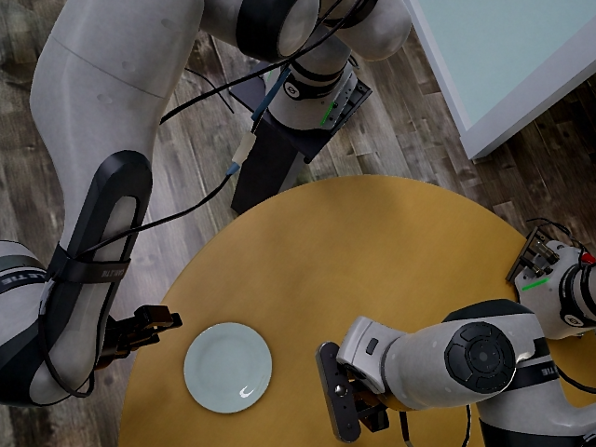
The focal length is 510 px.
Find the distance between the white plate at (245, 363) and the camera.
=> 36.6 inches
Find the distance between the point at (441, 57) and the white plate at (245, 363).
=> 69.1 inches
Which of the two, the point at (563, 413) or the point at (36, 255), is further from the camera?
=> The point at (36, 255)
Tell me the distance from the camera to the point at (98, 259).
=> 17.6 inches
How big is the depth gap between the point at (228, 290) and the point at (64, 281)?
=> 21.0 inches
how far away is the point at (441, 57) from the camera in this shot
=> 86.3 inches
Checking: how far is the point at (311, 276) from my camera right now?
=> 39.8 inches
